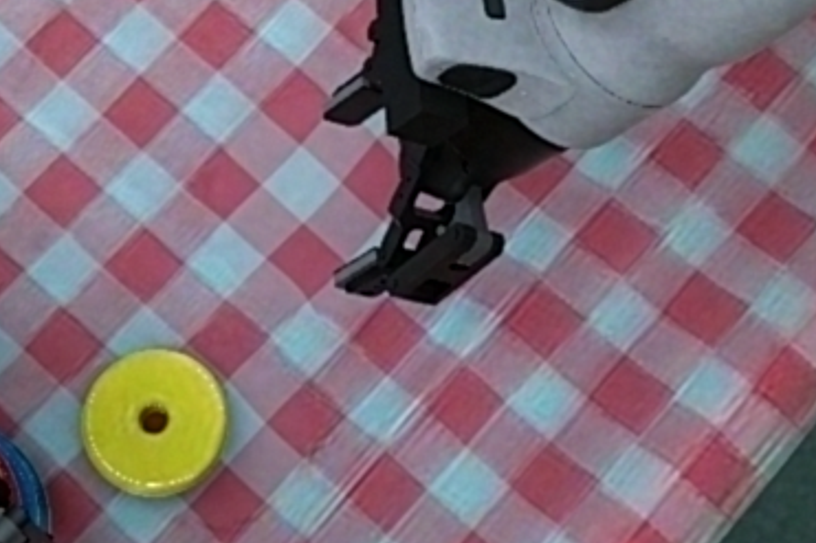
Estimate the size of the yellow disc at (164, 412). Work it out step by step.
Real size ≈ 7.5 cm
Edges: (103, 474), (206, 371)
Apparent size = √((206 - 103)² + (474 - 371)²) = 146 px
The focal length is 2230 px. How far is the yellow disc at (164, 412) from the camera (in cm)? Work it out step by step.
Distance = focal length × real size / apparent size = 2230 × 7.5 / 146 = 114.6 cm
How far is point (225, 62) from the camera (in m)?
1.234
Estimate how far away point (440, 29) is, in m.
0.926
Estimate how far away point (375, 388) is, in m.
1.167
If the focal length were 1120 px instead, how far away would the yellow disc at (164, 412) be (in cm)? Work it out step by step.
Distance = focal length × real size / apparent size = 1120 × 7.5 / 146 = 57.5 cm
